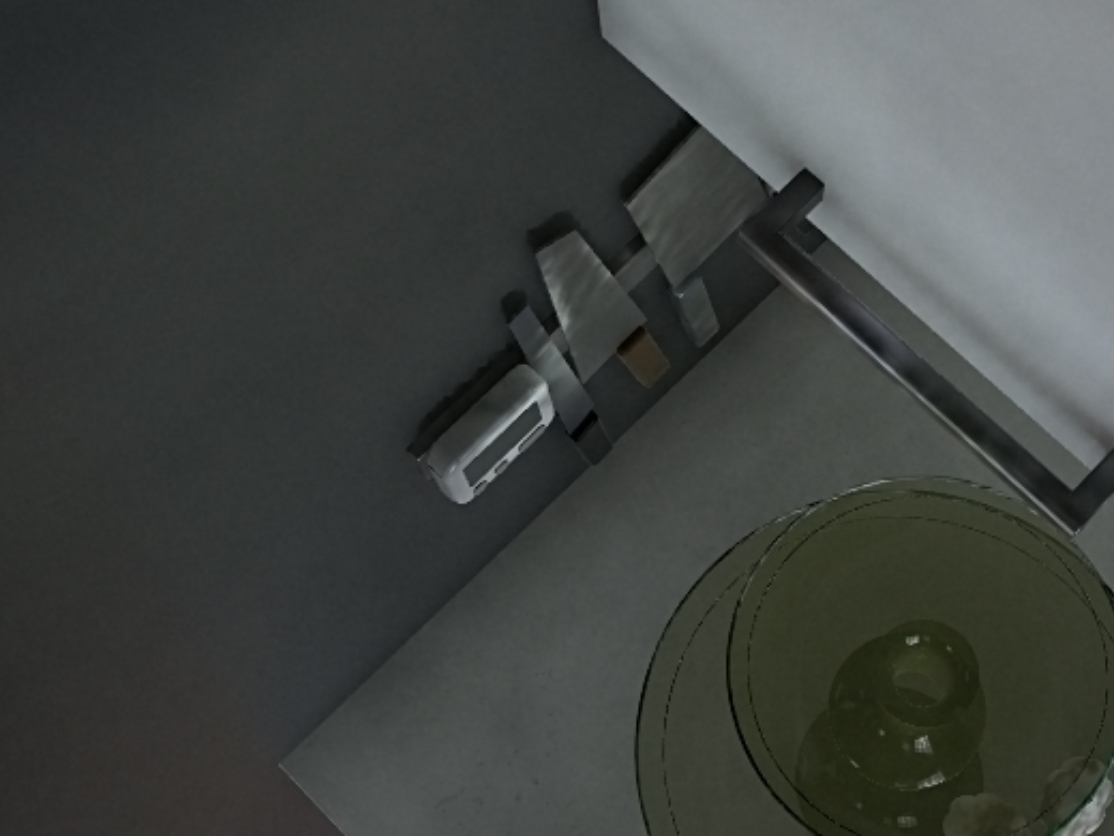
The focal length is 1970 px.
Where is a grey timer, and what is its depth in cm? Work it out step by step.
Position in the image: (498, 414)
Edge pixels: (439, 485), (546, 382)
Size in the image = √((546 - 439)² + (485 - 382)²) = 149 px
Actual size ≈ 7.6 cm
Distance from the camera = focal length × actual size / size in the image = 1970 × 7.6 / 149 = 100.5 cm
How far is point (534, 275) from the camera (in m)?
0.972
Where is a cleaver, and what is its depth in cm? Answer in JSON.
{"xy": [675, 228], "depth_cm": 104.7}
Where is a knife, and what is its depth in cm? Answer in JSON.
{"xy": [538, 350], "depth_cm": 101.8}
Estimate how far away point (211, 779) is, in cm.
115.3
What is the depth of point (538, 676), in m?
1.247
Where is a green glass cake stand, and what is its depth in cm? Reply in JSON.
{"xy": [857, 607], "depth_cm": 102.2}
